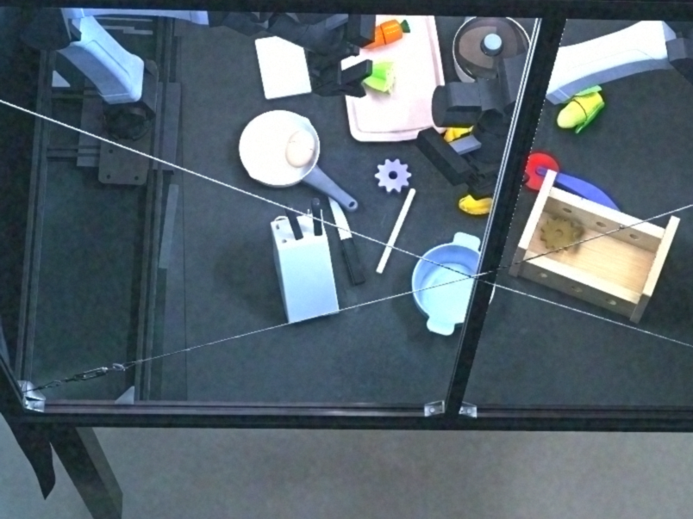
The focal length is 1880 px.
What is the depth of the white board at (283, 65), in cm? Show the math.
Real span ≈ 6.9 cm
Opposite edges: (260, 70), (305, 62)
Span in pixels = √((305 - 260)² + (70 - 62)²) = 46 px
Distance = focal length · real span / span in pixels = 1880 · 6.9 / 46 = 282.0 cm
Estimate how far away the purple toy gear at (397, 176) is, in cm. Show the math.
Real span ≈ 5.3 cm
Opposite edges: (375, 176), (411, 176)
Span in pixels = 411 - 375 = 36 px
Distance = focal length · real span / span in pixels = 1880 · 5.3 / 36 = 276.8 cm
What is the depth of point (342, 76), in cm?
246.5
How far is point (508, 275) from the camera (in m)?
2.73
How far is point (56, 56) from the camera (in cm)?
281.1
